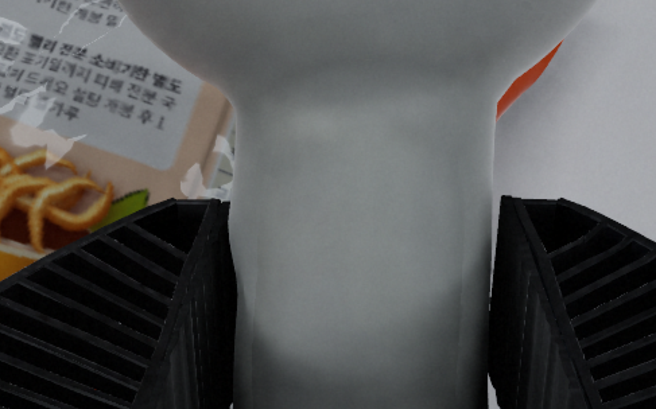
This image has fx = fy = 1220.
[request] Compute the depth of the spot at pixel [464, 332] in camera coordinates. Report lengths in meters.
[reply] 0.131 m from the camera.
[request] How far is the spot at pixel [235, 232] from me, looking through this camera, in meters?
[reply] 0.134 m.
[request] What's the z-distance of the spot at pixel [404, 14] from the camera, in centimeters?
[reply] About 11.8 cm from the camera.
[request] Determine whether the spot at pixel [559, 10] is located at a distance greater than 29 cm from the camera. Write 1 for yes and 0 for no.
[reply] 0
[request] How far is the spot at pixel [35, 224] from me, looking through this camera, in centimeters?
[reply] Approximately 24.1 cm.
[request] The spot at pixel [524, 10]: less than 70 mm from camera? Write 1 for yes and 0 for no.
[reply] 0
